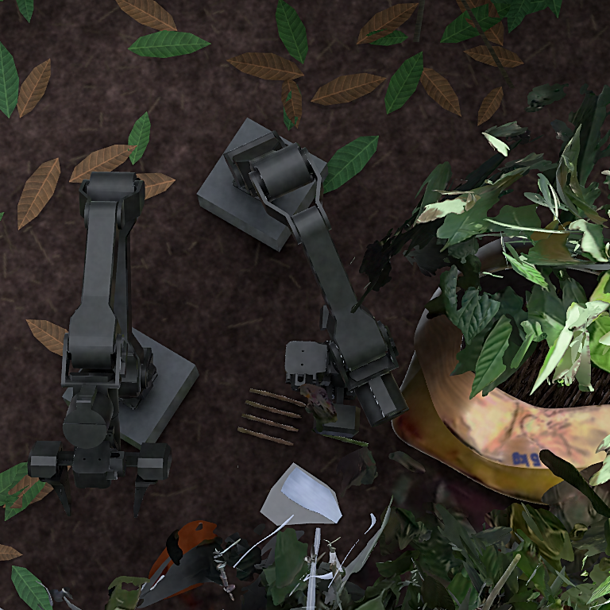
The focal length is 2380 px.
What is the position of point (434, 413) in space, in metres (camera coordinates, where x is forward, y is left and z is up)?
(3.357, -0.182, -0.153)

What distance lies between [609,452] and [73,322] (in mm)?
746

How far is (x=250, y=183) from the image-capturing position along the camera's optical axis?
3351 millimetres

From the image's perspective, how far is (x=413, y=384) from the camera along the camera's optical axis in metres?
3.381

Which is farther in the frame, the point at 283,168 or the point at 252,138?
the point at 252,138

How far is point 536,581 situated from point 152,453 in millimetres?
565

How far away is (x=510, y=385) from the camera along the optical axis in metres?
3.428

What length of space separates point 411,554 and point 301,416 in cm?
47.8

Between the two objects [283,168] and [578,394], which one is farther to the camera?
[578,394]

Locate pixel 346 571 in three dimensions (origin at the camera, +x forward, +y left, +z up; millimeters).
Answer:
(3086, -54, -346)

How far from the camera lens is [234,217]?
11.462ft

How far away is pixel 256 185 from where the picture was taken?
3.110m

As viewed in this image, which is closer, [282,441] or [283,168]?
[283,168]

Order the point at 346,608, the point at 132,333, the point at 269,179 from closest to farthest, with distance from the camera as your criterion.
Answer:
the point at 346,608 < the point at 269,179 < the point at 132,333

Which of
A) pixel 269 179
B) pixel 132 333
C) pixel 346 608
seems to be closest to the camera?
pixel 346 608

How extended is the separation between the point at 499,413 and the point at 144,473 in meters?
0.508

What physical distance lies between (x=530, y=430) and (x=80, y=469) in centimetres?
63.5

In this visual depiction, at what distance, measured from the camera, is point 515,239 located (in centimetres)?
338.0

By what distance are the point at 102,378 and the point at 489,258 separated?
2.013 ft

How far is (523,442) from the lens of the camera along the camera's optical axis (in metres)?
3.287

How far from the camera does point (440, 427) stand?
335.8cm

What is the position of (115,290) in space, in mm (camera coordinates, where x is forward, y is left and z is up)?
(3263, 260, 20)

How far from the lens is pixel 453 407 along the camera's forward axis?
3.316 m
